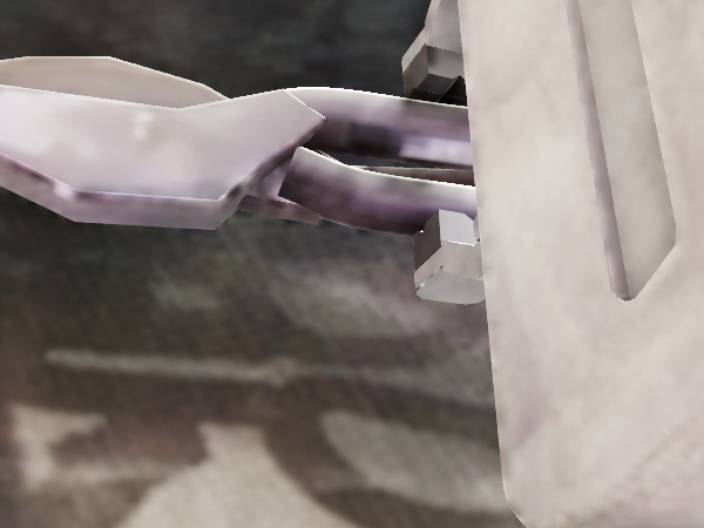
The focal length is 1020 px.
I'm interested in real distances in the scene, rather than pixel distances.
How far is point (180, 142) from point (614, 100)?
0.107m

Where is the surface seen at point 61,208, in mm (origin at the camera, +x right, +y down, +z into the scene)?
(-64, -12, 225)

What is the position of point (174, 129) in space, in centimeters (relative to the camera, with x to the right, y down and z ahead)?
(-4.0, -3.1, 23.1)

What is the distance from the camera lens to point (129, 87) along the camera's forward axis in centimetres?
24.0

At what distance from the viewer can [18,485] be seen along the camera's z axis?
240 mm

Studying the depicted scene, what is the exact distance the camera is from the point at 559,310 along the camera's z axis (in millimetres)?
161

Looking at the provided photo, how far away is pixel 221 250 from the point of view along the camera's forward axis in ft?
0.986

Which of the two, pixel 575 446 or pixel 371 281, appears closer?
pixel 575 446

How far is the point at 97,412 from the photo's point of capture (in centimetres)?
25.7

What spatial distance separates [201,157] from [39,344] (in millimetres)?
74

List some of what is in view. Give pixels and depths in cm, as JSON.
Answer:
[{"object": "tin snips", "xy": [110, 162], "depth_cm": 22.3}]

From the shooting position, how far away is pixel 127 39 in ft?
0.936

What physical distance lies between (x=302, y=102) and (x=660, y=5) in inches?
4.42

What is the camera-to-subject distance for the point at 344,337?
0.952ft

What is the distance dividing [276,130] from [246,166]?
0.012 metres

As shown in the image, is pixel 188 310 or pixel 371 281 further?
pixel 371 281

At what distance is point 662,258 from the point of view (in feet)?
0.468

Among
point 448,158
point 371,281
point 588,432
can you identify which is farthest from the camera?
point 371,281
